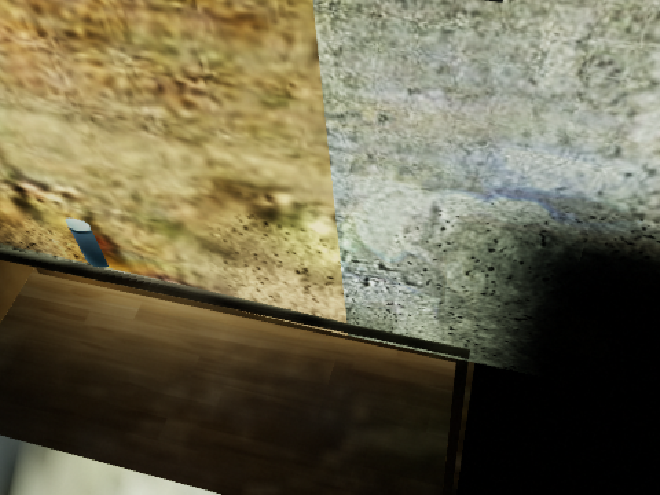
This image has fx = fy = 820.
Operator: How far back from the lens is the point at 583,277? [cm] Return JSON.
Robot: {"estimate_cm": 94}
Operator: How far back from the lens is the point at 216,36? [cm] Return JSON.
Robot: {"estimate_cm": 81}
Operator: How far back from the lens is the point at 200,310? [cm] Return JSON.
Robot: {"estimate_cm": 232}
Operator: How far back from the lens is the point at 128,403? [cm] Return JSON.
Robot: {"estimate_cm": 216}
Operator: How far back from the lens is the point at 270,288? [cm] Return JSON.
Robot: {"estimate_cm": 117}
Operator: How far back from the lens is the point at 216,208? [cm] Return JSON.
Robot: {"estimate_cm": 105}
